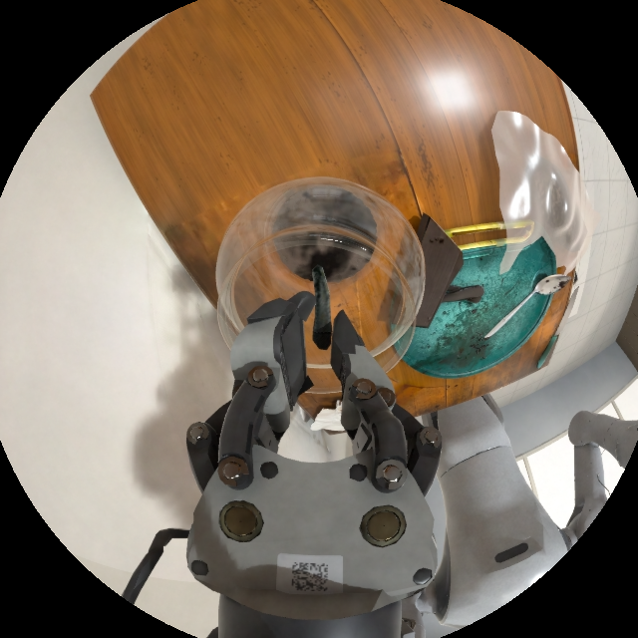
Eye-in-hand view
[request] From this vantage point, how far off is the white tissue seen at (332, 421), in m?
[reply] 0.482 metres.
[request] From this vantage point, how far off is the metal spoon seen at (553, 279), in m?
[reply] 0.228 metres.
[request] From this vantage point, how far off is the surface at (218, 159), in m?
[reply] 0.200 metres.
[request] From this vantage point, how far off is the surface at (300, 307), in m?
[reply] 0.094 metres.
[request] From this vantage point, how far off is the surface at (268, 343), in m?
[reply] 0.082 metres.
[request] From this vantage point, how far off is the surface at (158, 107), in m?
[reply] 0.147 metres.
